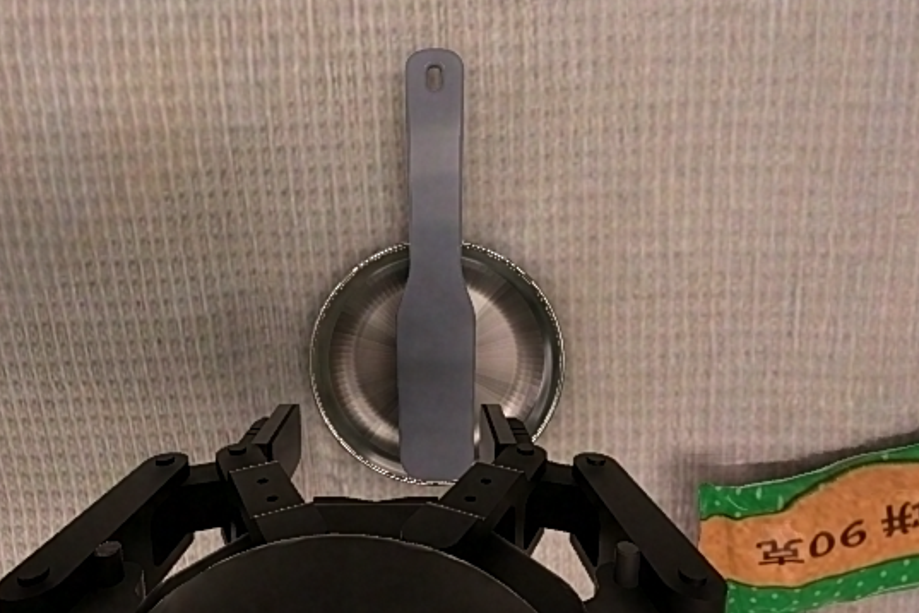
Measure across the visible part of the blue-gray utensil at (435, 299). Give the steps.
Physical size ≈ 20.7 cm
Edge pixels: (435, 47), (435, 481)
Apparent size = 481 − 47 = 434 px
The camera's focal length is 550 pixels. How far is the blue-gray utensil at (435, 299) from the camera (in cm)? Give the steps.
Depth = focal length × physical size / apparent size = 550 × 20.7 / 434 = 26.2 cm
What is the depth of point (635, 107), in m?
0.287
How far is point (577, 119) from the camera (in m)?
0.288
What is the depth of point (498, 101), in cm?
28.7
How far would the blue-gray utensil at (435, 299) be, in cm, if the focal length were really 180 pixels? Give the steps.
Depth = focal length × physical size / apparent size = 180 × 20.7 / 434 = 8.6 cm
